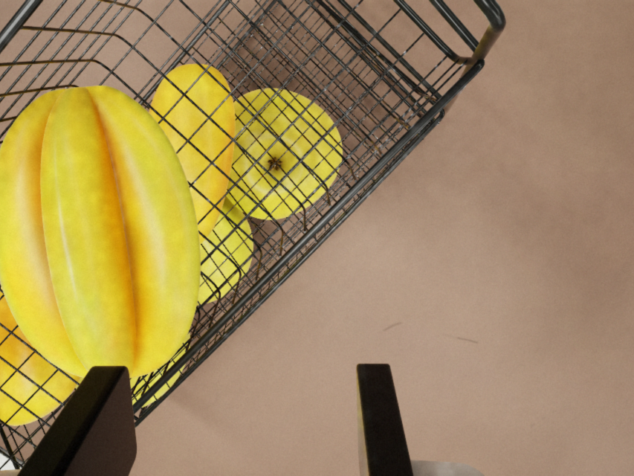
Please report the distance between the lens and the yellow fruit at (79, 239). Measure in cm. approx. 18.9 cm
Pixel (409, 433) and pixel (227, 312): which one is nearer to the camera? pixel (227, 312)
Which of the two, pixel (176, 226) or pixel (305, 5), is further from the camera? pixel (305, 5)
